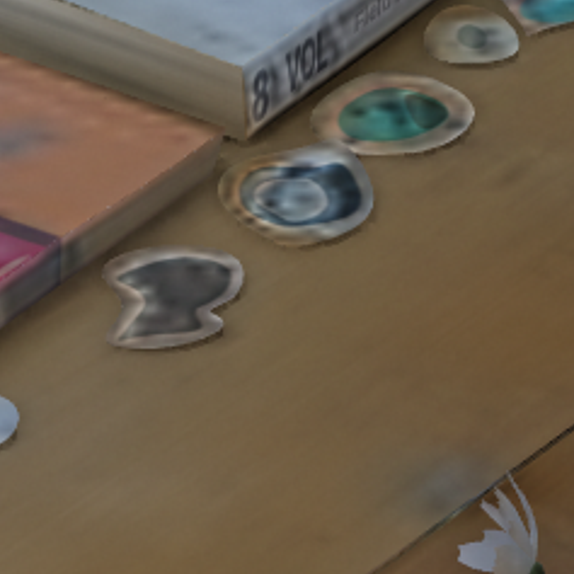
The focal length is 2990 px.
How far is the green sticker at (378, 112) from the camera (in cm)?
120.0
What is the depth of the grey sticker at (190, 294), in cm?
109.0
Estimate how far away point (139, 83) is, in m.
1.22
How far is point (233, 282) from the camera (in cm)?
110.4
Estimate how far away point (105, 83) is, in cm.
123.3
